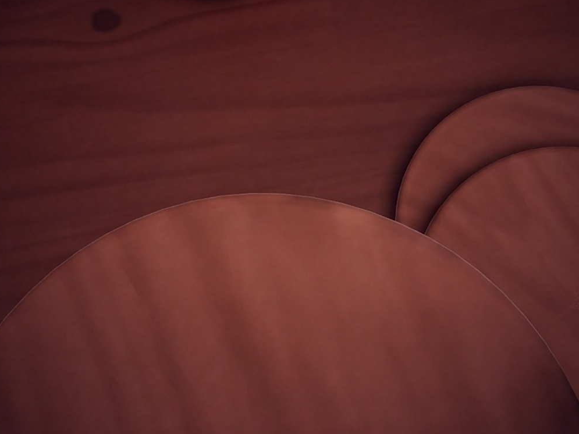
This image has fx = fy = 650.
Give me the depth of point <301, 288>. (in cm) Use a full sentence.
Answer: Relative to the camera, point <301, 288> sits at a depth of 8.9 cm.
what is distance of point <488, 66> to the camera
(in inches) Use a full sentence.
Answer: Point <488, 66> lies at roughly 7.9 in from the camera.
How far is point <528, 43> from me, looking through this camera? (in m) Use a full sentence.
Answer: The estimated depth of point <528, 43> from the camera is 0.203 m.
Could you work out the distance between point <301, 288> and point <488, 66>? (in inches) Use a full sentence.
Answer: The segment joining point <301, 288> and point <488, 66> has a length of 5.5 in.
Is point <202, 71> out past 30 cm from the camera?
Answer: no
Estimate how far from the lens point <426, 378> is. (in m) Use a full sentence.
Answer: Along the camera's viewing axis, point <426, 378> is 0.086 m out.
